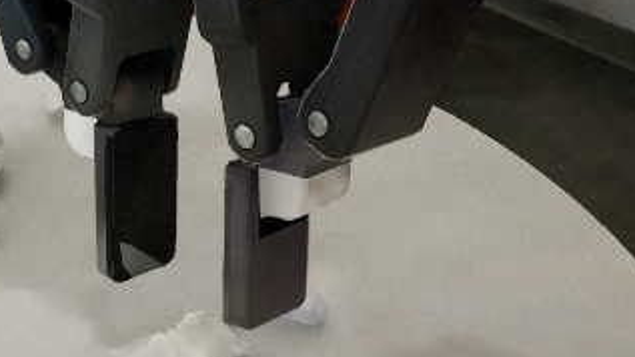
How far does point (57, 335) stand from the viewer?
0.32m

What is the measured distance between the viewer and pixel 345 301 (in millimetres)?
343

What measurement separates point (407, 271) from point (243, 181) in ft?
0.37

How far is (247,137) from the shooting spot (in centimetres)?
25.7

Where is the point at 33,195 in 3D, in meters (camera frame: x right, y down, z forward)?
(-0.089, 0.005, 0.405)

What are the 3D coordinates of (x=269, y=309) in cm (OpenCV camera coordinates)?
(-1.0, 2.8, 27.8)

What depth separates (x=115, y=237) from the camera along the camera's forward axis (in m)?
0.29

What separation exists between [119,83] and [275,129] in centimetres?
4.8

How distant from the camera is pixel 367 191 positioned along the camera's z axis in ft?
1.39

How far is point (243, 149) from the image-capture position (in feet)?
0.85

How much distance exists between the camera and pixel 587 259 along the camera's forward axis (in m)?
0.38

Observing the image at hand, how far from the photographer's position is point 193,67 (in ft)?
1.83

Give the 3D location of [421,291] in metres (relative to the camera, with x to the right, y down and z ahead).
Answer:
(0.028, 0.031, 0.352)

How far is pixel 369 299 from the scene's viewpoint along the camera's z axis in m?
0.34
